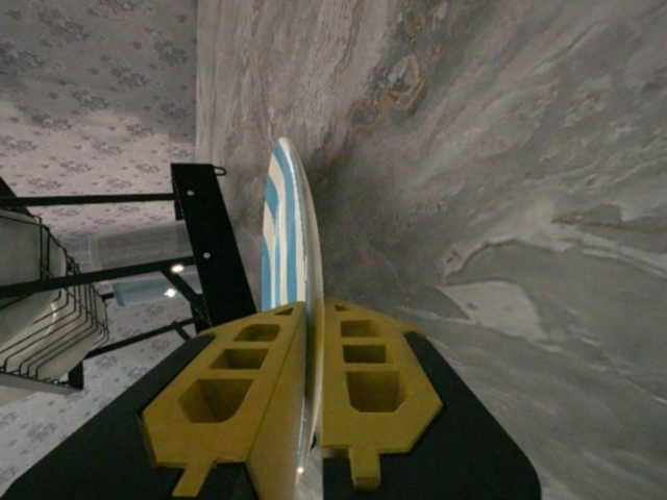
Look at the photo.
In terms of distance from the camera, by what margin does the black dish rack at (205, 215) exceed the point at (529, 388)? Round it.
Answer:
Approx. 9 in
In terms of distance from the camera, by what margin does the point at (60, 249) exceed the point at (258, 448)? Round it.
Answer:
Approx. 10 in
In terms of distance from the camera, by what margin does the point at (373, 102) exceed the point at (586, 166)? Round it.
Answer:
Approx. 2 in
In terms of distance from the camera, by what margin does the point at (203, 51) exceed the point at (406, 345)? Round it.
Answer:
Approx. 12 in
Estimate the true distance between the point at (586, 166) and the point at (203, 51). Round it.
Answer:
Approx. 19 in
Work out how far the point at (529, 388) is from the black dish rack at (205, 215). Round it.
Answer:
Approx. 13 in
